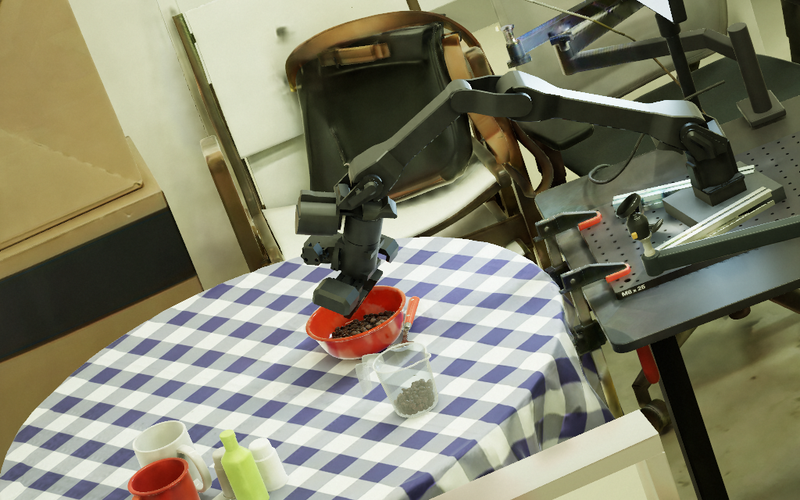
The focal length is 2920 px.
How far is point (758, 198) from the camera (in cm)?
437.0
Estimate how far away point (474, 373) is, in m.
4.316
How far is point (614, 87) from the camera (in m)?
5.694
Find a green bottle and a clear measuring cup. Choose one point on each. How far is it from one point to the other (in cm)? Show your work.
Green bottle: pixel (243, 489), depth ≈ 415.5 cm
Clear measuring cup: pixel (414, 395), depth ≈ 423.5 cm
Difference across the image ≈ 27.6 cm
Depth difference = 423.5 - 415.5 = 8.0 cm
Straight-line distance = √(difference across the image² + depth difference²) = √(27.6² + 8.0²) = 28.7 cm
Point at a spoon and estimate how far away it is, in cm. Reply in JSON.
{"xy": [412, 305], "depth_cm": 455.4}
